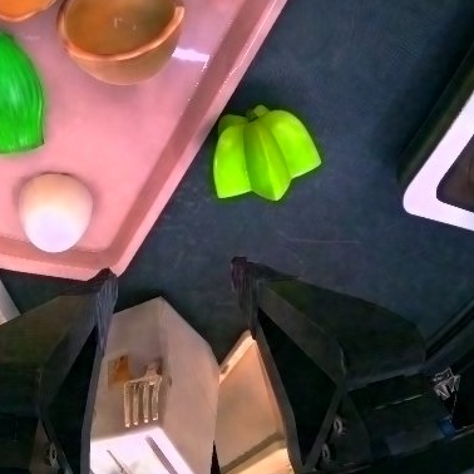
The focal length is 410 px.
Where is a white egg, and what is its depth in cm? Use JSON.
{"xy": [43, 201], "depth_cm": 18.6}
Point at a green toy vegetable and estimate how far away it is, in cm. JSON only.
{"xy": [13, 113], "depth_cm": 15.9}
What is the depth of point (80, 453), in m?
0.094
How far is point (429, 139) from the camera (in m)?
0.183
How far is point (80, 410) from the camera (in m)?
0.101
